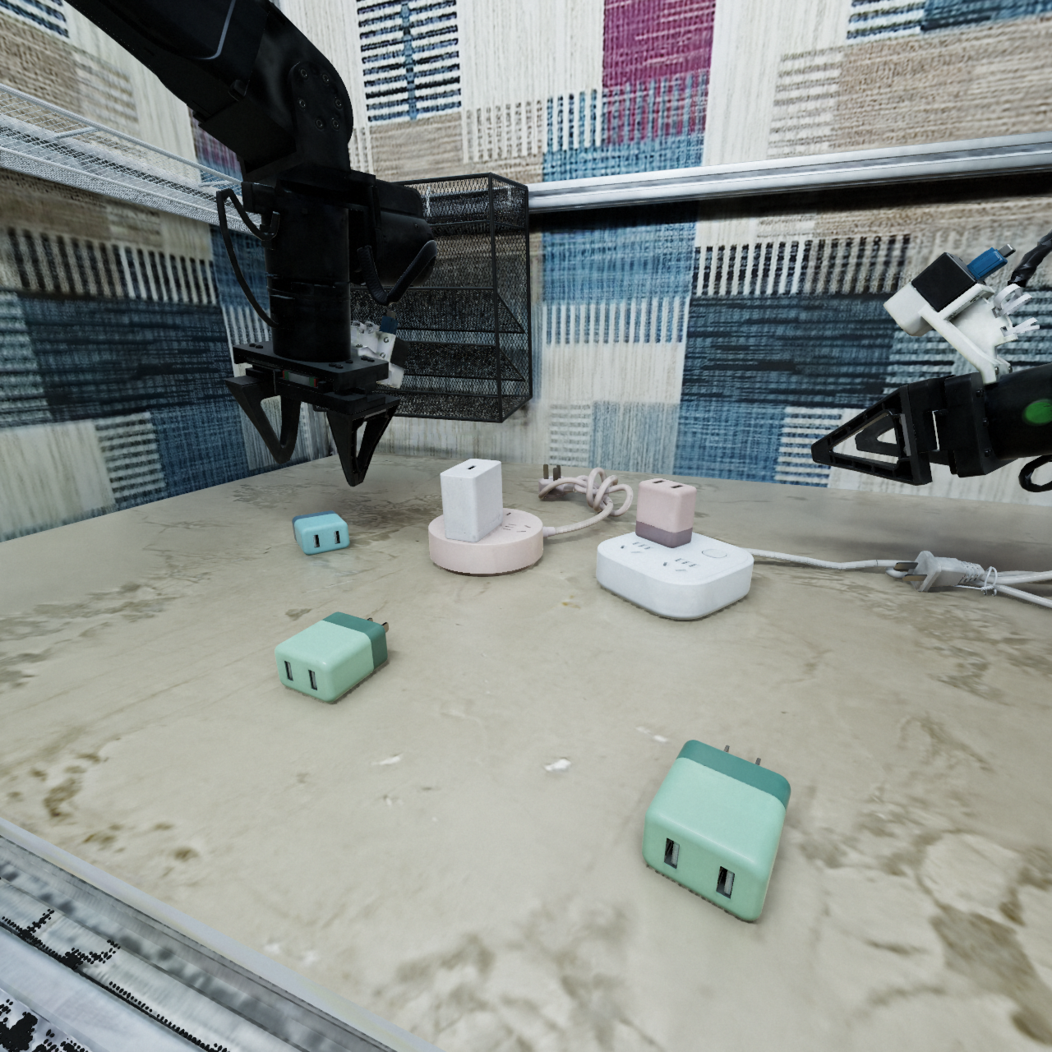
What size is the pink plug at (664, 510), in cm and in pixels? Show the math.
Physical size ≈ 5.2 cm
Endpoints: (661, 544), (668, 480)
Size in pixels = √((668 − 661)² + (544 − 480)²) = 64 px
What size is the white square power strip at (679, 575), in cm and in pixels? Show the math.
Physical size ≈ 11.2 cm
Endpoints: (596, 575), (752, 575)
Size in pixels = 752 − 596 = 156 px
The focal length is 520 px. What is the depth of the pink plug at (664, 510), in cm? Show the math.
Distance from the camera = focal length × physical size / size in pixels = 520 × 5.2 / 64 = 42.2 cm
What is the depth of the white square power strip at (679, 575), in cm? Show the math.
Distance from the camera = focal length × physical size / size in pixels = 520 × 11.2 / 156 = 37.3 cm
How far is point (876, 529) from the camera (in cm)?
53.5
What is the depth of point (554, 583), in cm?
41.3
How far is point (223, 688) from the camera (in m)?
0.287
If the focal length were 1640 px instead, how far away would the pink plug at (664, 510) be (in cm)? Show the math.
Distance from the camera = focal length × physical size / size in pixels = 1640 × 5.2 / 64 = 133.2 cm
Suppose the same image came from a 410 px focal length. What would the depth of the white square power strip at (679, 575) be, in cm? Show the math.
Distance from the camera = focal length × physical size / size in pixels = 410 × 11.2 / 156 = 29.4 cm
